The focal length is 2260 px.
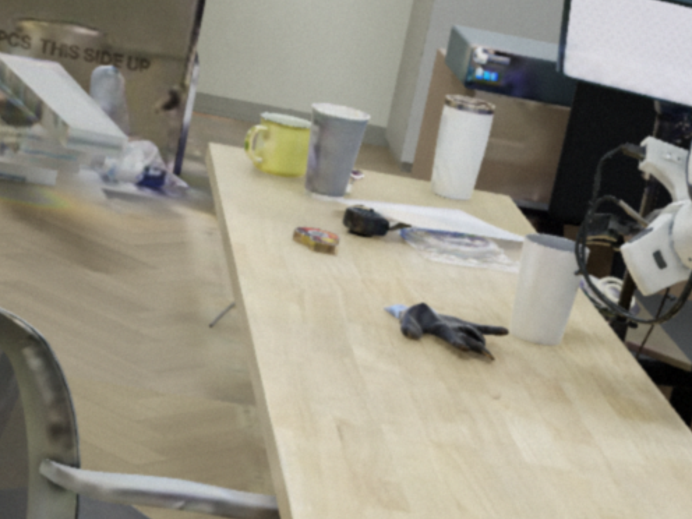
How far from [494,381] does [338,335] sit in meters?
0.199

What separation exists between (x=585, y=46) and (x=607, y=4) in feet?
0.325

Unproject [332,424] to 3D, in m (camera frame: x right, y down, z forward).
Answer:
(-0.014, 0.172, 2.353)

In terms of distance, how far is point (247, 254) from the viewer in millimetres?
3009

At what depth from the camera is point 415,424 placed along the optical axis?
7.916ft

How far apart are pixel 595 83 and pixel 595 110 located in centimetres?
106.7

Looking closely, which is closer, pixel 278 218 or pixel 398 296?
pixel 398 296

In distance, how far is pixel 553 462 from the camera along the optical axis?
2382 millimetres

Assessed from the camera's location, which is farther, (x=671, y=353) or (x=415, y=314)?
(x=671, y=353)

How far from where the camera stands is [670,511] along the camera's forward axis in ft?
7.549

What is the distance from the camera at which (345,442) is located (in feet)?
7.554

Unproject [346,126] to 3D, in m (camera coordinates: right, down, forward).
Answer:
(0.001, -0.201, 3.406)

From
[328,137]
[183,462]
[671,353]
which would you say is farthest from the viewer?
[183,462]

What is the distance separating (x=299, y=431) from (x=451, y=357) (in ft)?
1.450

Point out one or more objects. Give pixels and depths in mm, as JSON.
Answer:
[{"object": "white tumbler", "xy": [459, 170], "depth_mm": 3651}, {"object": "grey cup", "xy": [339, 133], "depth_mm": 3408}, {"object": "yellow mug", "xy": [282, 137], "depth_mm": 3534}]

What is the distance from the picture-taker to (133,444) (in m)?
4.288

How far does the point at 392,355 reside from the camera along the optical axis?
266.8 centimetres

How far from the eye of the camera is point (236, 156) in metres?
3.643
